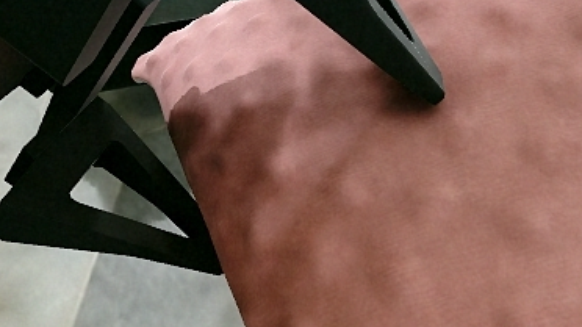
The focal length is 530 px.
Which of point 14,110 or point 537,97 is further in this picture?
point 14,110

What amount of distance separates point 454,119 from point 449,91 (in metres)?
0.01

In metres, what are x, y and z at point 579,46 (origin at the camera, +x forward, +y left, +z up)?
(0.148, -0.072, 0.029)

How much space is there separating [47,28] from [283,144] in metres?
0.07

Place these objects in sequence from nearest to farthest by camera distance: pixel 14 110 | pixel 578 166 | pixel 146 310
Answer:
pixel 578 166 → pixel 146 310 → pixel 14 110

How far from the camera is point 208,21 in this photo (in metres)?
0.21

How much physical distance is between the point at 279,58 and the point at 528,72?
67 mm

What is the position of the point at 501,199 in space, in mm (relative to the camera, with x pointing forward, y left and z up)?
(125, -46, -8)

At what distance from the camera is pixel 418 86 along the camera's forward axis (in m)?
0.13

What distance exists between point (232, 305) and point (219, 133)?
0.36 meters

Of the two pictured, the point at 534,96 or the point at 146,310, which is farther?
the point at 146,310

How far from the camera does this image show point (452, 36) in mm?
155

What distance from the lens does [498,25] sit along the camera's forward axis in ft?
0.51

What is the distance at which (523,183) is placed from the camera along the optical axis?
127 mm

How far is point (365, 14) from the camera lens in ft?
0.38

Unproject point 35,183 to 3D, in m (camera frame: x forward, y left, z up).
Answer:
(0.152, 0.078, -0.006)

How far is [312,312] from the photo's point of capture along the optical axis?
12.4 centimetres

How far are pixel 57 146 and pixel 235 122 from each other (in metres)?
0.06

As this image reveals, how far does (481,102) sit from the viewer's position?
14.0 cm

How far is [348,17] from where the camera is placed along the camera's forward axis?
11.6cm

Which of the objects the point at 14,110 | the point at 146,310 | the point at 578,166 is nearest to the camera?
the point at 578,166
